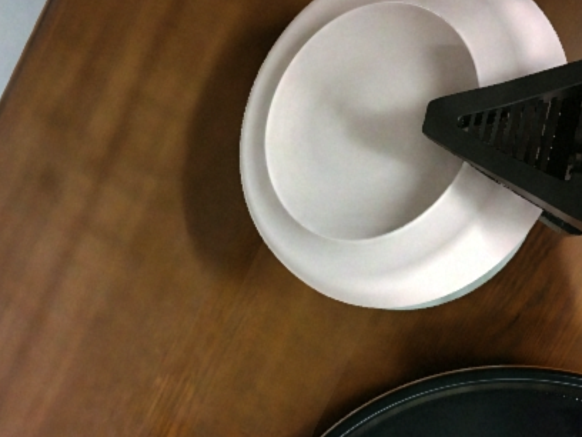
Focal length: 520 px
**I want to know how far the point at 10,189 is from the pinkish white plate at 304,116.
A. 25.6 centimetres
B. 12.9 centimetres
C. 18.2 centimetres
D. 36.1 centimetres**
A.

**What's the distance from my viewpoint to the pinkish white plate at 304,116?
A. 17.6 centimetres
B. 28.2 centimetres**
B.

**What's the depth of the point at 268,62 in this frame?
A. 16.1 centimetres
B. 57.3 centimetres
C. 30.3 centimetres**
C.

